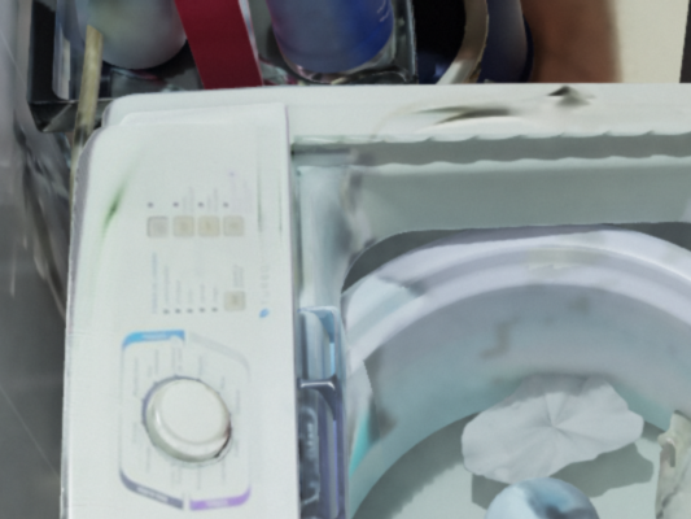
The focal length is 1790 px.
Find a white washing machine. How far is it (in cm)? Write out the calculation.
Location: (169, 312)
Edges: (61, 478), (299, 472)
Size in the image = √((299 - 61)² + (478 - 472)²) = 238 px
Physical size ≈ 17.1 cm
Distance = focal length · physical size / size in the image = 1790 · 17.1 / 238 = 128.6 cm
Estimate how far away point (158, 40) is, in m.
1.563
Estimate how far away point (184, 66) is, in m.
1.602
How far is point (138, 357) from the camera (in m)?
1.266
